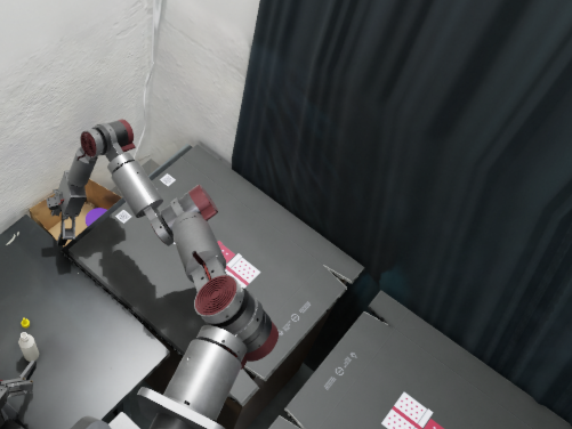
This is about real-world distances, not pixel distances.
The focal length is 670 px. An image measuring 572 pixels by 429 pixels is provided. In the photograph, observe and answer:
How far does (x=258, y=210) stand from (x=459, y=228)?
56.8 centimetres

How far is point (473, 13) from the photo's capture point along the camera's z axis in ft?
3.935

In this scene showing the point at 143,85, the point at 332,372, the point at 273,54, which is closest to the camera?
the point at 273,54

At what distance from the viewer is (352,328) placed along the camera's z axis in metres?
1.748

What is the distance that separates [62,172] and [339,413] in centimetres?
100.0

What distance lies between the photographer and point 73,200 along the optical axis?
1.533m

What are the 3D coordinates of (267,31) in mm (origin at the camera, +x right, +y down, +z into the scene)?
(-45, -408, 1517)

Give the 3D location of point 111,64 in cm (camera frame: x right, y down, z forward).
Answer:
(-46.4, -40.0, 174.3)

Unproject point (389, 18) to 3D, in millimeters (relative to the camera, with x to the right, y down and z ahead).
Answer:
(187, -363, 1304)

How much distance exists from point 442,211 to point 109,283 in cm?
81.9

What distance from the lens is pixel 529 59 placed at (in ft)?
3.925

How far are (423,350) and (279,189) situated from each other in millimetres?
563

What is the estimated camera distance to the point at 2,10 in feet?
4.310

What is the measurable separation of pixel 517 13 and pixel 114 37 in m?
0.969

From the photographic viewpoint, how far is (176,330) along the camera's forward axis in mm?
1631

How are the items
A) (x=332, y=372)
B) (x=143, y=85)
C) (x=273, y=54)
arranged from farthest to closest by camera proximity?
1. (x=143, y=85)
2. (x=332, y=372)
3. (x=273, y=54)

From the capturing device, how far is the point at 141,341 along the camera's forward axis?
1.628 metres

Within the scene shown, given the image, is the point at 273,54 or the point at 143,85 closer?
the point at 273,54

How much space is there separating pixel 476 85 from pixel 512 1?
0.576ft

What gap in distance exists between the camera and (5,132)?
5.061ft

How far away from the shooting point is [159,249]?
1750 millimetres

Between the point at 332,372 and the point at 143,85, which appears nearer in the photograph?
the point at 332,372
